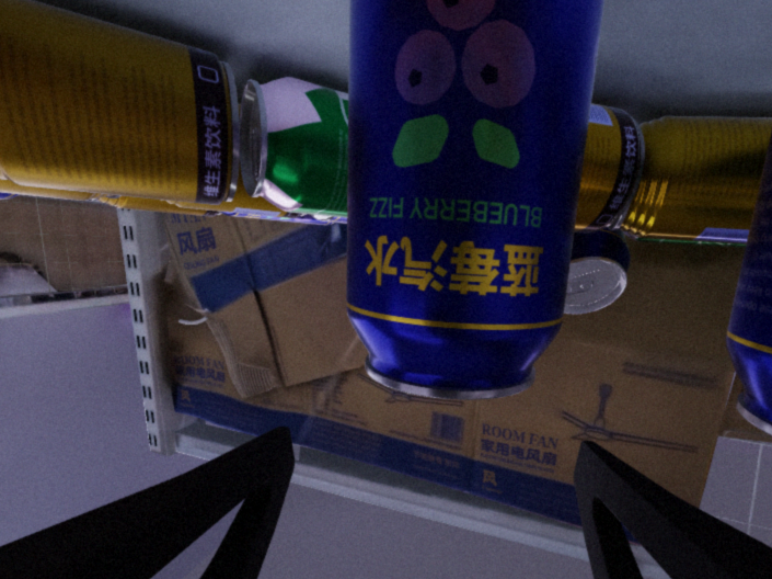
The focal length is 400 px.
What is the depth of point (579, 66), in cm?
9.0
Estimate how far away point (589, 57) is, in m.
0.093
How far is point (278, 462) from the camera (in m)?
0.105
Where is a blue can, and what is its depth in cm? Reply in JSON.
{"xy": [513, 84], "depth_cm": 8.3}
